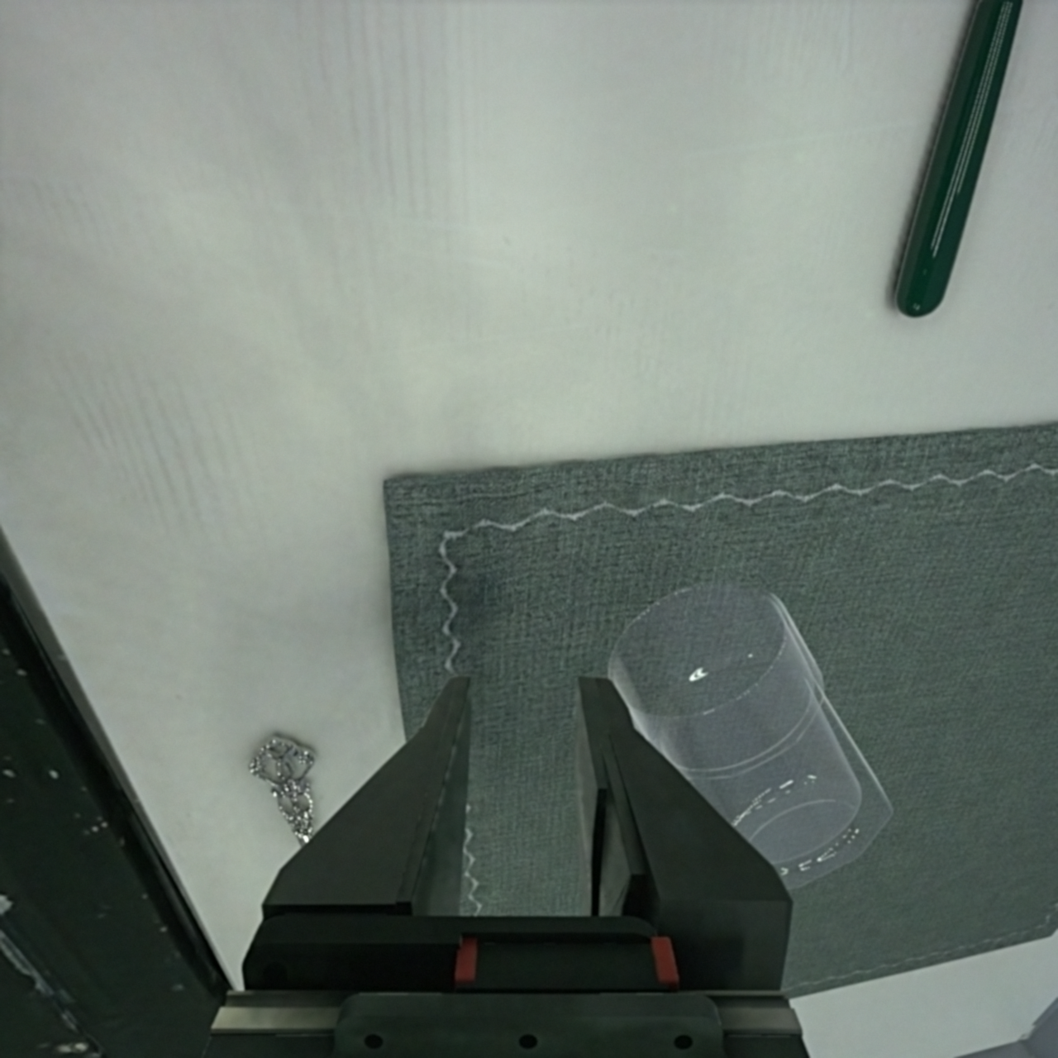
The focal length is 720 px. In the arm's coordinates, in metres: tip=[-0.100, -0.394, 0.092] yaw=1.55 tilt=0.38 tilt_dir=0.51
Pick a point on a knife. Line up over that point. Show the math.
Knife: pixel (941, 239)
Where the gripper would land: (482, 541)
Offset right in the picture ≈ 0.141 m
Offset up in the picture ≈ 0.097 m
Picture right, in the arm's axes = (cos(yaw), sin(yaw)) = (cos(1.55), sin(1.55)) = (0.021, 1.000)
Picture up, in the arm's axes = (-sin(yaw), cos(yaw)) = (-1.000, 0.021)
Move = offset right × picture right + offset up × picture up = 0.141 × (0.021, 1.000) + 0.097 × (-1.000, 0.021) = (-0.094, 0.143) m
Goal = tip + move = (-0.100, -0.394) + (-0.094, 0.143) = (-0.194, -0.251) m
Length of the move = √((-0.094)² + 0.143²) = 0.171 m
Already lined up (within 0.02 m)? 0.171 ≥ 0.02, so no
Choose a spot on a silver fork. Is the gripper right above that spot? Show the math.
Silver fork: pixel (306, 816)
Where the gripper would land: (482, 541)
Offset right in the picture ≈ -0.084 m
Offset up in the picture ≈ -0.142 m
Picture right, in the arm's axes = (cos(yaw), sin(yaw)) = (cos(1.55), sin(1.55)) = (0.021, 1.000)
Picture up, in the arm's axes = (-sin(yaw), cos(yaw)) = (-1.000, 0.021)
Move = offset right × picture right + offset up × picture up = -0.084 × (0.021, 1.000) + (-0.142) × (-1.000, 0.021) = (0.140, -0.087) m
Goal = tip + move = (-0.100, -0.394) + (0.140, -0.087) = (0.040, -0.481) m
Length of the move = √(0.140² + (-0.087)²) = 0.165 m
Lined up (within 0.02 m)? 0.165 ≥ 0.02, so no
